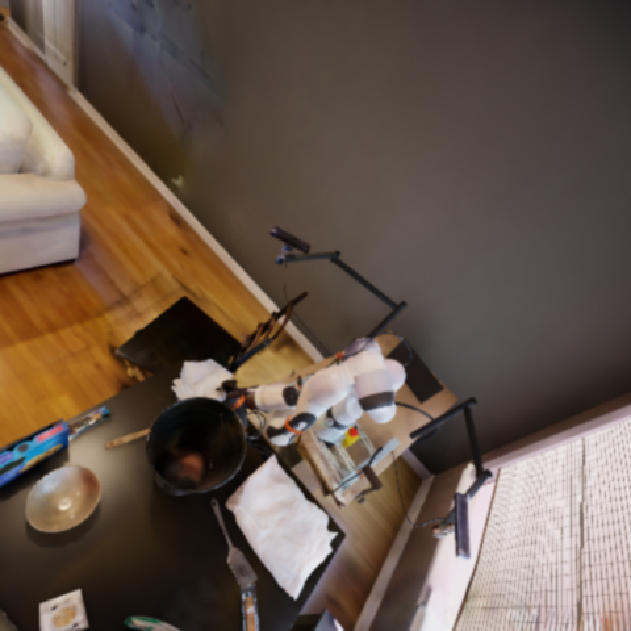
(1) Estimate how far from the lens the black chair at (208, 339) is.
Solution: ~188.7cm
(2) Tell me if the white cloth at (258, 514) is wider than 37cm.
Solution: no
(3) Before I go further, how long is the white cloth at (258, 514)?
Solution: ~37.9cm
